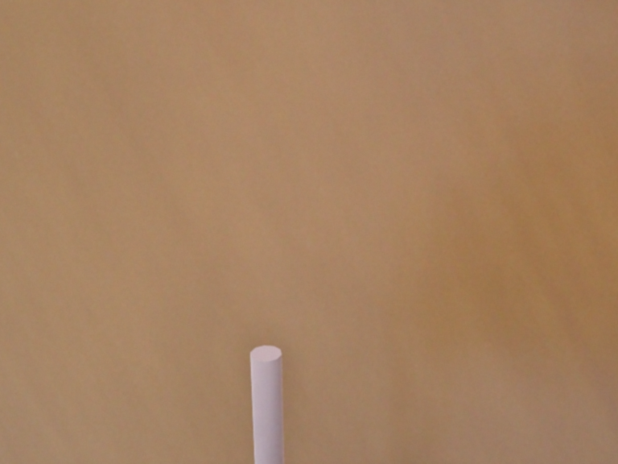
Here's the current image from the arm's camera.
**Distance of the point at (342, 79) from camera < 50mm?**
nope

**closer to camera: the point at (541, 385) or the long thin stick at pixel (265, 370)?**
The long thin stick at pixel (265, 370) is closer.

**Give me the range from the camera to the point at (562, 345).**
It's 120mm away.

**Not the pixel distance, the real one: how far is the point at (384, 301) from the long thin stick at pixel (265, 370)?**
Roughly 41mm in a straight line.

